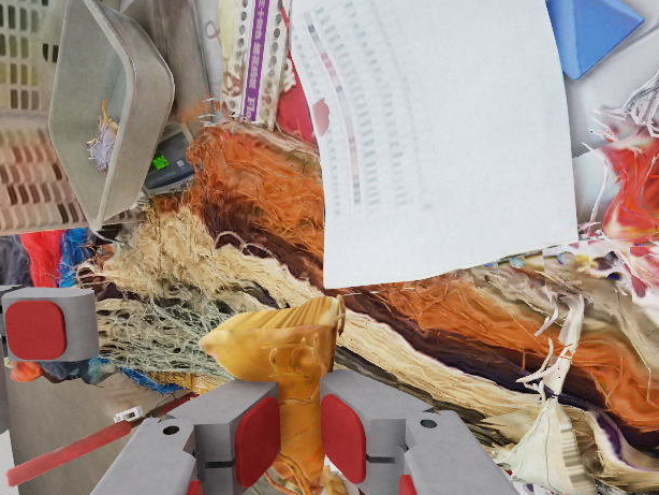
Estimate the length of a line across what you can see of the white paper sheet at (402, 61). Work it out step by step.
Physical span ≈ 22.0 cm
Endpoints: (299, 76), (554, 40)
Span in the image = √((554 - 299)² + (76 - 40)²) = 258 px
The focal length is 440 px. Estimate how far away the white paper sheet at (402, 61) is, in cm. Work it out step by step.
Depth = focal length × physical span / span in the image = 440 × 22.0 / 258 = 37.5 cm
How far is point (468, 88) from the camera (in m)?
0.352
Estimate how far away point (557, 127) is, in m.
0.306
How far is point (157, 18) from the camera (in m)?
0.555
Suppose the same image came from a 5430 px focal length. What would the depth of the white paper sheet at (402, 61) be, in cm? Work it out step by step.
Depth = focal length × physical span / span in the image = 5430 × 22.0 / 258 = 463.0 cm
